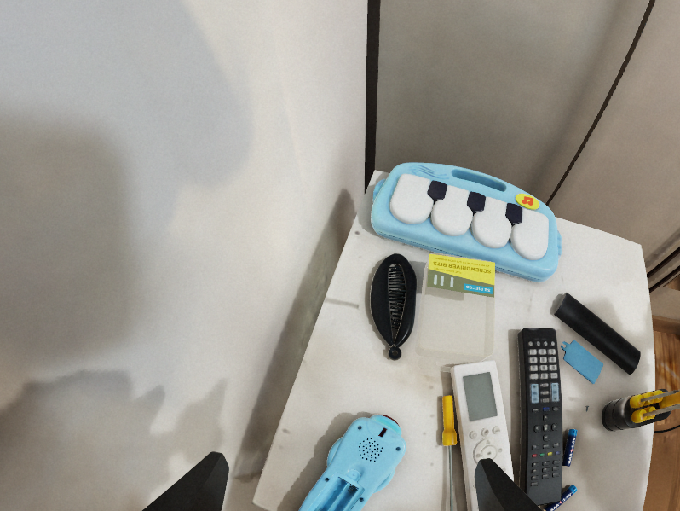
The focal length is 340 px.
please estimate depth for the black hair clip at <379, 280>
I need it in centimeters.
The camera is 39.8 cm from the black hair clip at <379, 280>.

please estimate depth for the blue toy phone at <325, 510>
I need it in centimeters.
The camera is 26.9 cm from the blue toy phone at <325, 510>.

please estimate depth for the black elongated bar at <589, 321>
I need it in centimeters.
The camera is 34.6 cm from the black elongated bar at <589, 321>.

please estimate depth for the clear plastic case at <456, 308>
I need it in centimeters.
The camera is 35.0 cm from the clear plastic case at <456, 308>.

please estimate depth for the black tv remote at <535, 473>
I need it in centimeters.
The camera is 26.2 cm from the black tv remote at <535, 473>.

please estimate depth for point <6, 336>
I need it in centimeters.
The camera is 9.2 cm from point <6, 336>.

